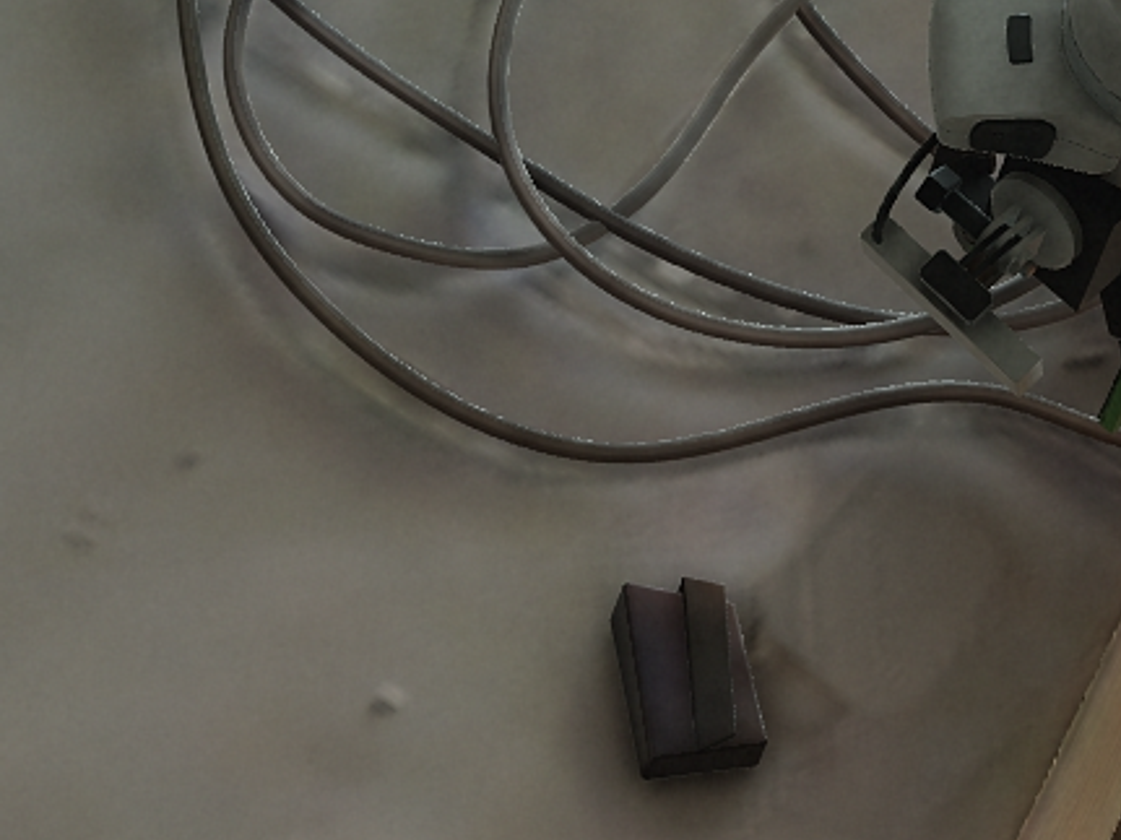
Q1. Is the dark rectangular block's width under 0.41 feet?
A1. yes

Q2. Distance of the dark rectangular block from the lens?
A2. About 9.1 feet.

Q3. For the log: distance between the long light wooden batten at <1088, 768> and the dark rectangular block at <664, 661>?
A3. That's roughly 0.6 feet.

